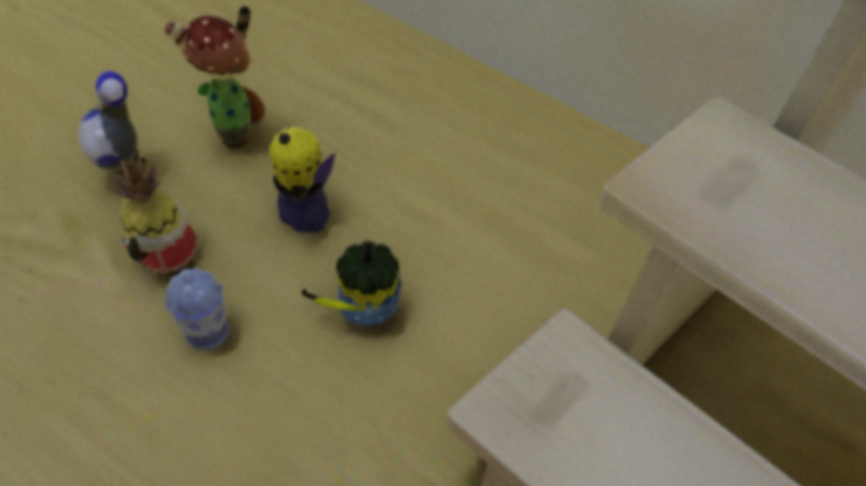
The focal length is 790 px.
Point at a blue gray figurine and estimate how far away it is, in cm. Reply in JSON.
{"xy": [97, 134], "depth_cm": 36.9}
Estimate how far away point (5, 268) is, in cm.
37.6
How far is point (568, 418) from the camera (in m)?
0.273
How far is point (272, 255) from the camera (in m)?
0.379
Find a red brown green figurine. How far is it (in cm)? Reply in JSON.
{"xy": [209, 55], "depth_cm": 36.2}
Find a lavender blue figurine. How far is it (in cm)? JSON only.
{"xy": [195, 305], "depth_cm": 32.2}
